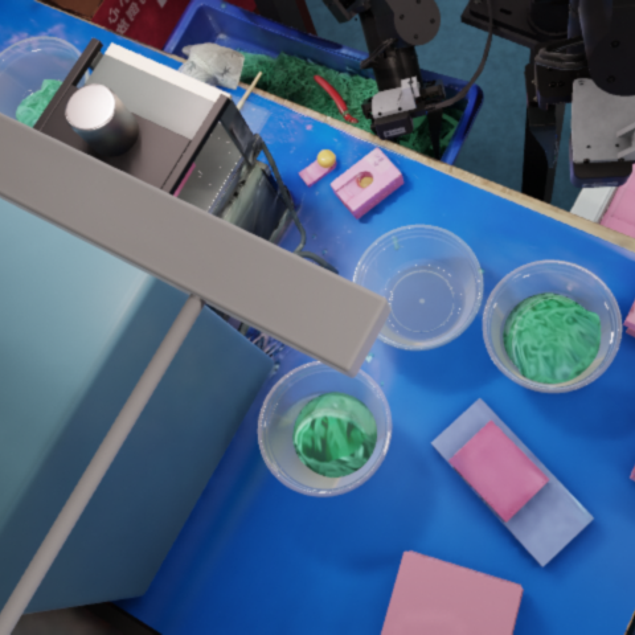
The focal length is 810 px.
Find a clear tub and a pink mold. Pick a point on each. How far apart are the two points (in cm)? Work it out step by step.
Clear tub: at (275, 443), depth: about 82.5 cm
Pink mold: at (380, 171), depth: about 91.6 cm
Gap across the image: about 31.3 cm
Depth gap = 91.6 - 82.5 = 9.1 cm
Total distance = sqrt(gap across the image^2 + depth gap^2) = sqrt(31.3^2 + 9.1^2) = 32.6 cm
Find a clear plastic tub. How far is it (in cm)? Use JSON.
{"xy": [430, 318], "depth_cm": 88.9}
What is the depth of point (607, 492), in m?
0.82
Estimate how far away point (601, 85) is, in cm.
51.3
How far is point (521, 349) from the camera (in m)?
0.84
